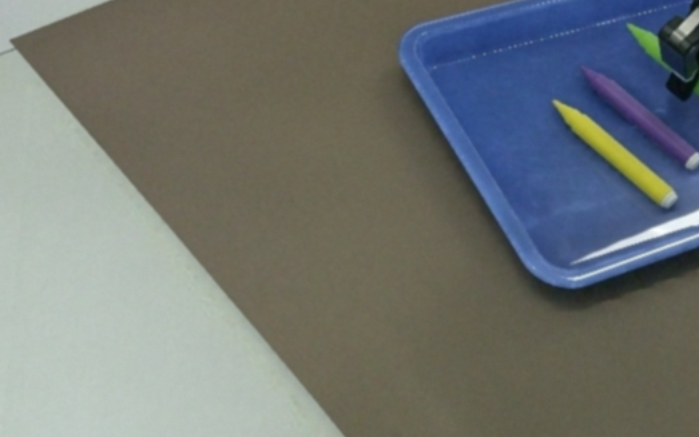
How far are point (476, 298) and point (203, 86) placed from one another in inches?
10.85

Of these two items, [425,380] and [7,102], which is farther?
[7,102]

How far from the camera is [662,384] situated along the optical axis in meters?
0.870

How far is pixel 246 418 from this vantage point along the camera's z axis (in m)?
0.823

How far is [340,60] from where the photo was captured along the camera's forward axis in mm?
1021

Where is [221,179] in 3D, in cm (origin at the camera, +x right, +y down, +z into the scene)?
(-9.4, -2.8, 93.5)

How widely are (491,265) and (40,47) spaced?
15.32 inches

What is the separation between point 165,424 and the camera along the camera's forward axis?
81.4cm

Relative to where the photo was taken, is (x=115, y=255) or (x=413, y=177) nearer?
(x=115, y=255)

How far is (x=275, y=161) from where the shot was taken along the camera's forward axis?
0.951 meters

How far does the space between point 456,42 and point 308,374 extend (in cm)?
32.6

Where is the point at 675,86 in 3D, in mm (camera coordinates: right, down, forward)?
(262, -106, 1005)

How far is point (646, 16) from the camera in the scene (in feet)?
3.569

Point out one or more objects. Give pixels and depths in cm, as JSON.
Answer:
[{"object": "yellow pen", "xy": [615, 158], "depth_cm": 96.9}, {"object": "purple pen", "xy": [614, 92], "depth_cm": 100.7}]

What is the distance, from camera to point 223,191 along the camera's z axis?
3.046 ft

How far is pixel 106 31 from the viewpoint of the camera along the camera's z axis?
3.324ft

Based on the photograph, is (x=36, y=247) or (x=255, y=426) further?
(x=36, y=247)

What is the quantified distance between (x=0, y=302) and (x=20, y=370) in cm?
5.5
